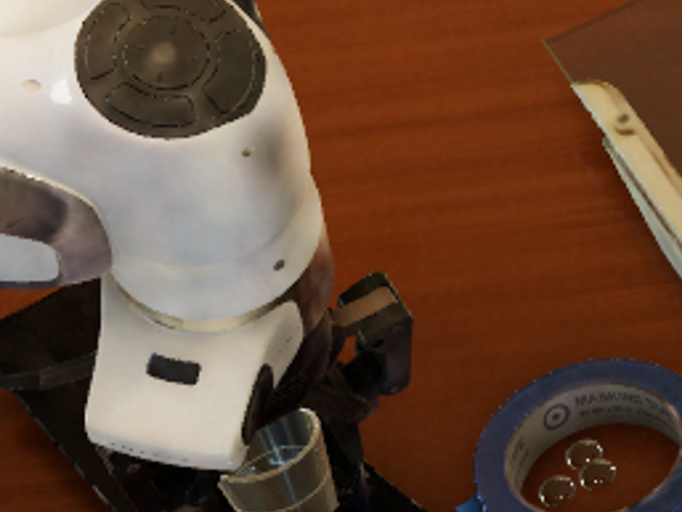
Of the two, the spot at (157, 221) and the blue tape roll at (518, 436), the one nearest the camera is the spot at (157, 221).
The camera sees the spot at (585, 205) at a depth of 8.4 feet.
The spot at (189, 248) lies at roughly 7.0 feet from the camera.
